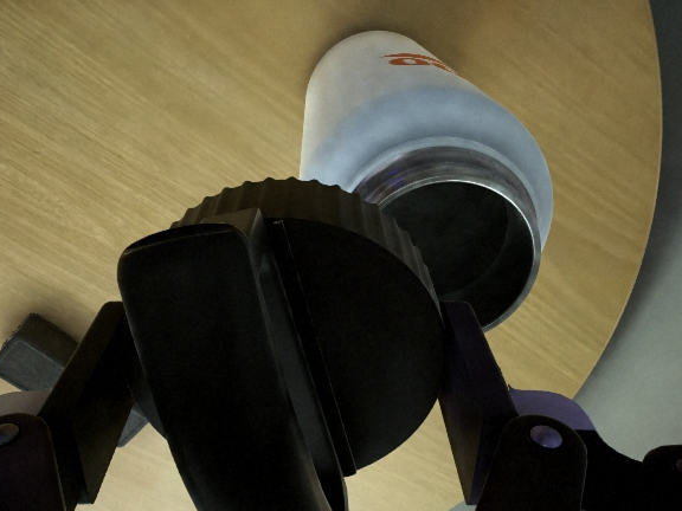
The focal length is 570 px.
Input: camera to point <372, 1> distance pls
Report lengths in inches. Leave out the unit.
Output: 13.8
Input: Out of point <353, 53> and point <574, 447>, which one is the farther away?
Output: point <353, 53>
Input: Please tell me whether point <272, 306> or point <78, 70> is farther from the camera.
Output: point <78, 70>
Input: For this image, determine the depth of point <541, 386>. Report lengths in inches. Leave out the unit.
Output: 19.3
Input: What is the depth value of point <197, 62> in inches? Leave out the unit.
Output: 14.2
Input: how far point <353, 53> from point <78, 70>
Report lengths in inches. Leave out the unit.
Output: 7.5
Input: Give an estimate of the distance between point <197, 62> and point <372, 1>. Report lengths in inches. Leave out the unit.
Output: 4.6
